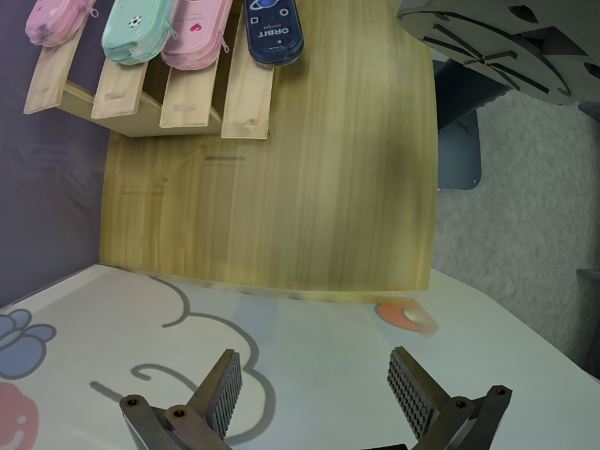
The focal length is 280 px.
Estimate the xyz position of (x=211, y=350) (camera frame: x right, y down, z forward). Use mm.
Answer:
(-100, 141, 279)

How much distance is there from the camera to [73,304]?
0.274 meters

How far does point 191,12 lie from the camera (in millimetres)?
243

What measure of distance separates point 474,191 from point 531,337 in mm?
1050

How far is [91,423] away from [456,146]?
3.825 feet

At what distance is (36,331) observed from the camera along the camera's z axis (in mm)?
196

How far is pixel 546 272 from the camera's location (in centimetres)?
117.0

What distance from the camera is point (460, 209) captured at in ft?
3.789

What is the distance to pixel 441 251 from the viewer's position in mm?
1167

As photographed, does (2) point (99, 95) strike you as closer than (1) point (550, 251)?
Yes

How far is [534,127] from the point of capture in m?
1.124

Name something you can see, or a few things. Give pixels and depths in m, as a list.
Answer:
- mint green pencil case [140,24]: 0.186 m
- dark blue pencil case [266,33]: 0.303 m
- pink pencil case [65,20]: 0.143 m
- wooden tiered rack [253,85]: 0.351 m

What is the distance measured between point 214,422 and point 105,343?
0.803 feet

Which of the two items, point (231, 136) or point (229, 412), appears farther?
point (231, 136)

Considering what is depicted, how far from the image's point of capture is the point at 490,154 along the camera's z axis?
1.138 m

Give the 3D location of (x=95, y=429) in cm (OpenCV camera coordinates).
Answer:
(-16.0, 16.0, 13.0)

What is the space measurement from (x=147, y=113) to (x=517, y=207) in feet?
5.257

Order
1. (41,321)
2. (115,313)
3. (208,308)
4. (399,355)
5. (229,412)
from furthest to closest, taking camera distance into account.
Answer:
1. (208,308)
2. (115,313)
3. (41,321)
4. (399,355)
5. (229,412)
